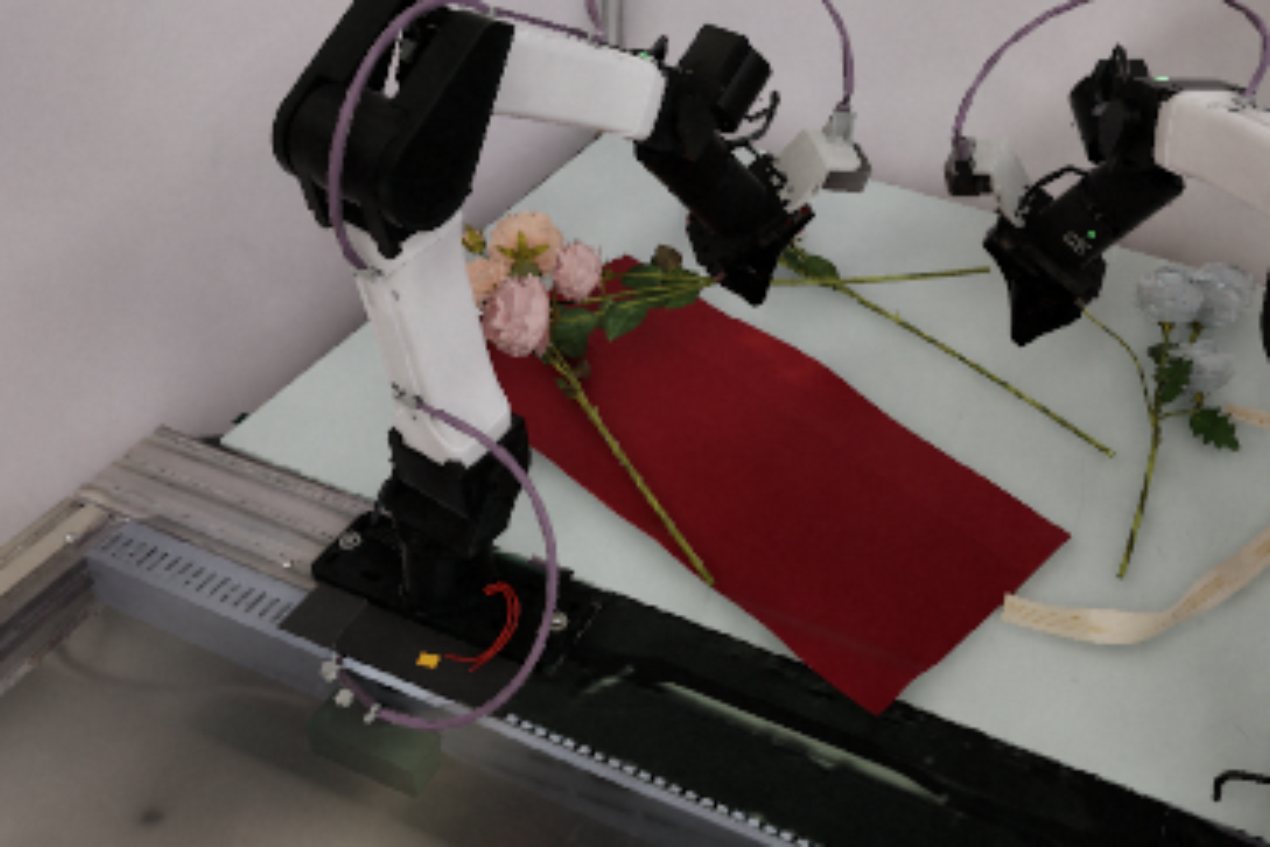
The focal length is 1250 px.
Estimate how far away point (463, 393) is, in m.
0.79
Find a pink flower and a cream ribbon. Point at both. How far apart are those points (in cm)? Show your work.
Pink flower: at (512, 309), depth ≈ 98.7 cm
Cream ribbon: at (1093, 621), depth ≈ 93.5 cm
Difference in the image plane ≈ 50.4 cm
Depth difference = 98.7 − 93.5 = 5.2 cm
Distance = √(difference in the image plane² + depth difference²) = √(50.4² + 5.2²) = 50.7 cm
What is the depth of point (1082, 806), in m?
0.81
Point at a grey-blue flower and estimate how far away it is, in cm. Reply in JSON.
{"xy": [1187, 365], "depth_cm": 115.0}
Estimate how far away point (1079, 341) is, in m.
1.27
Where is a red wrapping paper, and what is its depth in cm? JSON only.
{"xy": [676, 390], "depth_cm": 113.1}
